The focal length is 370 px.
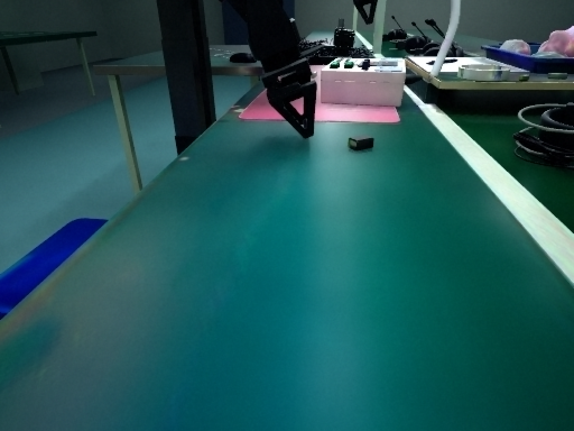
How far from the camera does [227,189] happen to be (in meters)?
0.439

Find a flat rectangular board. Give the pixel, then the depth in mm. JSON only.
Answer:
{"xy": [516, 84], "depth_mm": 710}

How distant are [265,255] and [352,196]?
0.145 m

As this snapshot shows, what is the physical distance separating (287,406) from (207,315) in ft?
0.284

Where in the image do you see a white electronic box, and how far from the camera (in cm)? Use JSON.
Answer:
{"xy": [381, 81], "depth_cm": 77.5}

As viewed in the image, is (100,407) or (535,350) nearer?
(100,407)

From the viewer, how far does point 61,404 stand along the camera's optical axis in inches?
7.83

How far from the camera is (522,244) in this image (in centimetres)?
33.1

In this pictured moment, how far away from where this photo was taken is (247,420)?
7.49 inches

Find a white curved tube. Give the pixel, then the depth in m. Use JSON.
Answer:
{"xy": [442, 55], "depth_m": 0.759}

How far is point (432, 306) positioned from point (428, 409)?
0.081m

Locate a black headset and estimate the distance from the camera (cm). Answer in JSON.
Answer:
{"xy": [558, 137], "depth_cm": 51.8}

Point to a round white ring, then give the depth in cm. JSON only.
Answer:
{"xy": [474, 75], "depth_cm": 71.4}

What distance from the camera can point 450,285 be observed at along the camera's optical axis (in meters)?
0.282

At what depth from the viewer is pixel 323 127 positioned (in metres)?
0.669

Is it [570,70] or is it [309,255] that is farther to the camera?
[570,70]

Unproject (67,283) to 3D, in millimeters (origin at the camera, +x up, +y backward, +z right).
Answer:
(-52, -288, -169)

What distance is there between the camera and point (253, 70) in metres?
1.301

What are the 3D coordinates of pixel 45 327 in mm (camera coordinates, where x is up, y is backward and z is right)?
(-74, -248, -160)

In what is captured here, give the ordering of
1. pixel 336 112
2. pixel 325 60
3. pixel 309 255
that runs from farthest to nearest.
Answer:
pixel 325 60 → pixel 336 112 → pixel 309 255

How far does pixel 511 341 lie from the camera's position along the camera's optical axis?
0.766ft

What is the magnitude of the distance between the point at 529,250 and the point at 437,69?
1.852 ft
